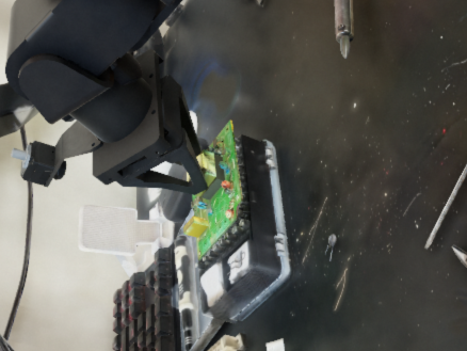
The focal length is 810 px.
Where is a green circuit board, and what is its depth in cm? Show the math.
Position in the image: (224, 177)
Endpoints: (205, 254), (230, 119)
Size in the image = sqrt((230 - 205)^2 + (254 - 119)^2) = 137 px
True size ≈ 12.0 cm
Depth = focal length * true size / size in the image = 810 * 12.0 / 137 = 70.9 cm
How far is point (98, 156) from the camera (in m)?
0.62
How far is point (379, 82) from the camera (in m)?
0.65
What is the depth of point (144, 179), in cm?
65.4
